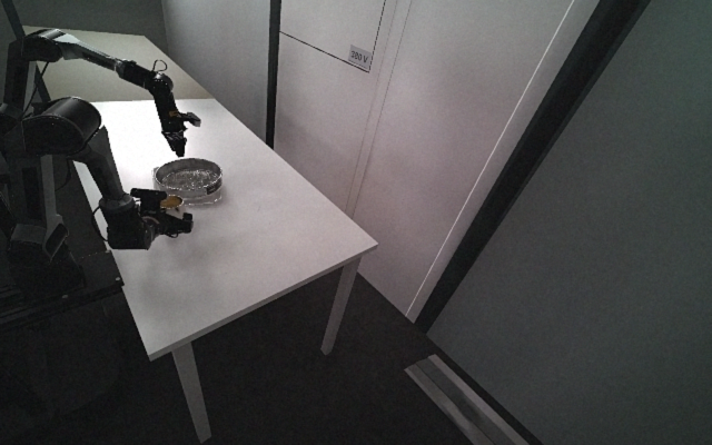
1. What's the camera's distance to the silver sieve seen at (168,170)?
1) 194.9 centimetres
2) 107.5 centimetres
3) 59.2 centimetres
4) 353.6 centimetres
2) 107.5 centimetres
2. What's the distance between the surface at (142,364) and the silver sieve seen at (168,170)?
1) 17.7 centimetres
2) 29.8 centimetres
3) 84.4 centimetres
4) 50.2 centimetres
3) 84.4 centimetres
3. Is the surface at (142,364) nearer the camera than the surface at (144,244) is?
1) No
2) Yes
1) No
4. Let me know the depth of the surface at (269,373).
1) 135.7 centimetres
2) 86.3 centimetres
1) 135.7 centimetres
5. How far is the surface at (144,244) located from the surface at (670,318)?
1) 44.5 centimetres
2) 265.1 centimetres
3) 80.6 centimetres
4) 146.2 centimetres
4) 146.2 centimetres
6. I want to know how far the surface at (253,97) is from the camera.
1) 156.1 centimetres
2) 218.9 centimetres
2) 218.9 centimetres
